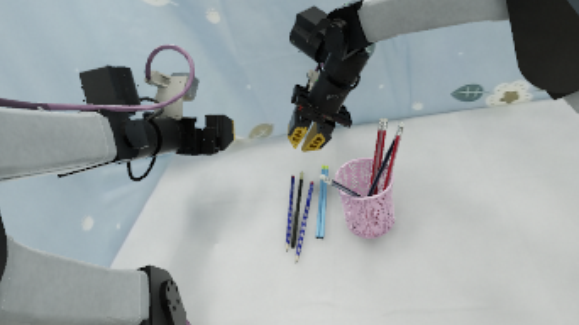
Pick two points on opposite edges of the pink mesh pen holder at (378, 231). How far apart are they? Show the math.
Real span ≈ 12.4 cm
Edge pixels: (364, 157), (364, 238)
Span in the image = 238 − 157 = 81 px
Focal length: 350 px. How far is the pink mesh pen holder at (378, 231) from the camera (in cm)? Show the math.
Distance from the camera = focal length × real span / span in the image = 350 × 12.4 / 81 = 53.6 cm
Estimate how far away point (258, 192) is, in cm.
67.5
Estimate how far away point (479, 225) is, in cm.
52.5
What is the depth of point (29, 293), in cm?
23.0
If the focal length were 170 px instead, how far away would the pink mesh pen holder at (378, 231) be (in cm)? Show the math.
Distance from the camera = focal length × real span / span in the image = 170 × 12.4 / 81 = 26.0 cm
